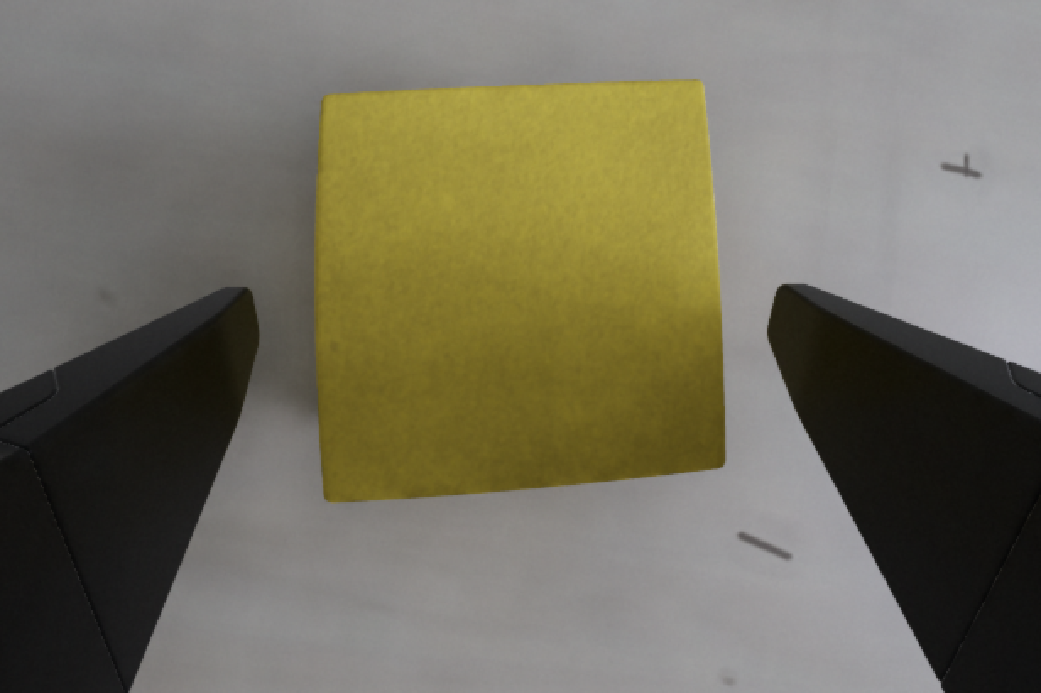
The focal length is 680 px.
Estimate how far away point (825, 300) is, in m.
0.10
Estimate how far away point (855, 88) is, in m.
0.17
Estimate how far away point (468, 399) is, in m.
0.10
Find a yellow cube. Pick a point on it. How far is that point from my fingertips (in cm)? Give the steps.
Where the fingertips would meet: pixel (515, 315), depth: about 11.4 cm
Yellow cube: pixel (533, 325), depth: about 10.0 cm
Ahead = object depth - fingertip depth = 10.0 - 11.4 = -1.4 cm
Right of the fingertips: about 0.2 cm
Down from the fingertips: about 0.1 cm
Total distance = sqrt(ahead^2 + right^2 + down^2) = sqrt((-1.4)^2 + 0.2^2 + 0.1^2) = 1.4 cm
